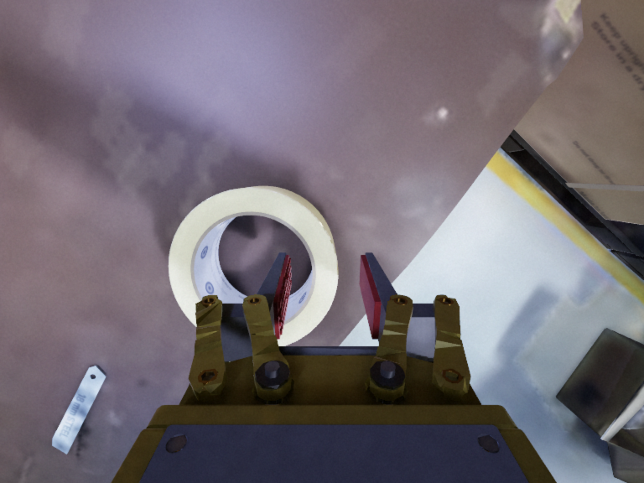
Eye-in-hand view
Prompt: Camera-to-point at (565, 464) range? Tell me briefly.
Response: 46.1 inches.

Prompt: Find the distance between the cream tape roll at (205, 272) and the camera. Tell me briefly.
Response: 8.4 inches or so.

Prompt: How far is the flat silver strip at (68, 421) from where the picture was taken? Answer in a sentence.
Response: It's about 10.7 inches away.

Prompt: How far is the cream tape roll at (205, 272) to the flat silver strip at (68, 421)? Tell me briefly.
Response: 8.1 inches or so.

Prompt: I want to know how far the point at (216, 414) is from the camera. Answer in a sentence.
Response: It's 3.0 inches away.

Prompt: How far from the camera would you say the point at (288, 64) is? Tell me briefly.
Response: 8.5 inches, roughly.

